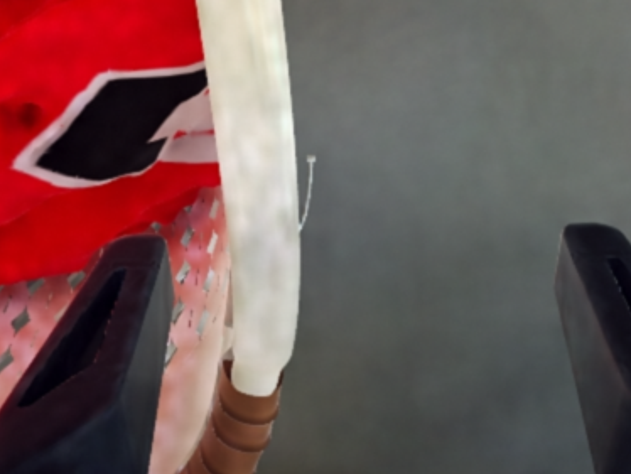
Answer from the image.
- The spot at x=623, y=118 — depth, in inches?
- Depth: 11.6 in.
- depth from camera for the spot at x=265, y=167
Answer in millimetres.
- The depth is 115 mm.
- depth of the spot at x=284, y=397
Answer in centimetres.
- Approximately 36.0 cm.
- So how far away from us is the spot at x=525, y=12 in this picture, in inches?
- 11.0 in from the camera.
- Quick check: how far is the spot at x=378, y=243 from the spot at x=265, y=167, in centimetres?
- approx 21.0 cm
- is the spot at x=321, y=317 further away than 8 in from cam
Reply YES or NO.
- YES
